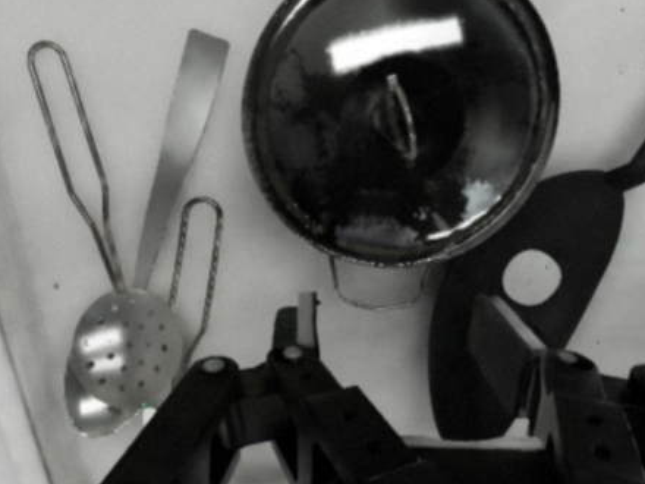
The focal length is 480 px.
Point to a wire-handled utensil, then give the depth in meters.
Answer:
(122, 294), 0.207 meters

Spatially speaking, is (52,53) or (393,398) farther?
(393,398)

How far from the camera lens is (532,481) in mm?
86

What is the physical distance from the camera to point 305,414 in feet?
0.310

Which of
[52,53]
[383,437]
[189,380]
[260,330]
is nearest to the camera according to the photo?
[383,437]

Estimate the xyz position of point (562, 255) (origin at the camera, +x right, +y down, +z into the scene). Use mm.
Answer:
(101, 6, 212)

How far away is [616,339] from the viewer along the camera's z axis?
0.226 meters

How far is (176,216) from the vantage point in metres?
0.201

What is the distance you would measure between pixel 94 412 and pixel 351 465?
6.62 inches

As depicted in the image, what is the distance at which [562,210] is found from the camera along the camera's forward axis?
0.200 m

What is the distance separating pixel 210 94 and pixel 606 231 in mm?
166

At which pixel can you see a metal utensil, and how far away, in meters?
(208,294), 0.210 meters

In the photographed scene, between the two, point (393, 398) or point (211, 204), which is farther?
point (393, 398)

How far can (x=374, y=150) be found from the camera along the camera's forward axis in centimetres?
15.2

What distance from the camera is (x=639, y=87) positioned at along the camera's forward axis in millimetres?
192

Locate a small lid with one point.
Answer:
[431,150]

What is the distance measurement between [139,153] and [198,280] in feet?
0.194

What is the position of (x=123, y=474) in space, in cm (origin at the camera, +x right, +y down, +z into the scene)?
(-3.4, 3.9, 8.1)

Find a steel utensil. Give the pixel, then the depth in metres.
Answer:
(182, 138), 0.188 metres

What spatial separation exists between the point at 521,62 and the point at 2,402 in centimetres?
24.8

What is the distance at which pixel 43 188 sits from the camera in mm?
196
